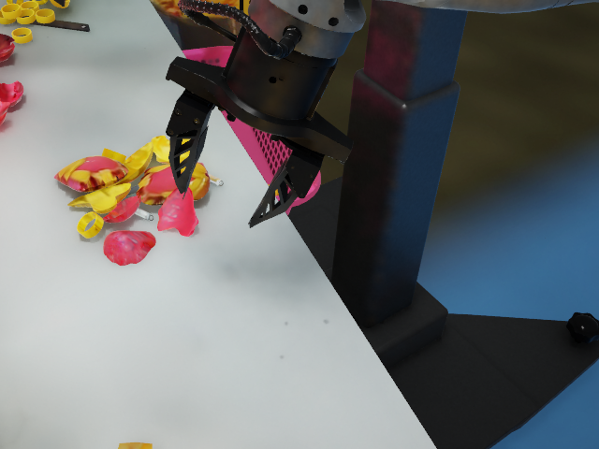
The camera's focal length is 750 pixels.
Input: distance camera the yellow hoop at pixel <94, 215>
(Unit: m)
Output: approximately 0.73 m
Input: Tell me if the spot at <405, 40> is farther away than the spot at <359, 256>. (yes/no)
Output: no
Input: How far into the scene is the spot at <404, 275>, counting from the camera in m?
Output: approximately 1.34 m
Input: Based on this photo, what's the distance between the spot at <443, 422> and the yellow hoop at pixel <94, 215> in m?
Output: approximately 0.84 m
